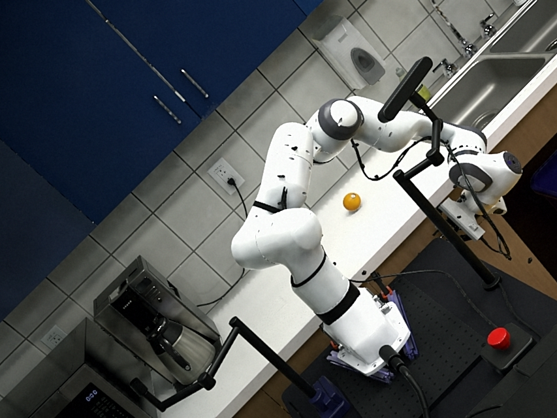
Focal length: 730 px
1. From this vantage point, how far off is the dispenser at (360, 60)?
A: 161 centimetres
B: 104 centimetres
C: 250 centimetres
C
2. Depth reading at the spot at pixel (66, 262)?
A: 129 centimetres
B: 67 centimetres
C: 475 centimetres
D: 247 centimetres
D
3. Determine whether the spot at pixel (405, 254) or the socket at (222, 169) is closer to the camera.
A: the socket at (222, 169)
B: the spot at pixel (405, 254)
B
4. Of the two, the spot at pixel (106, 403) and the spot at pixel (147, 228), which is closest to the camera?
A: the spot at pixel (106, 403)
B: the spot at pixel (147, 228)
A
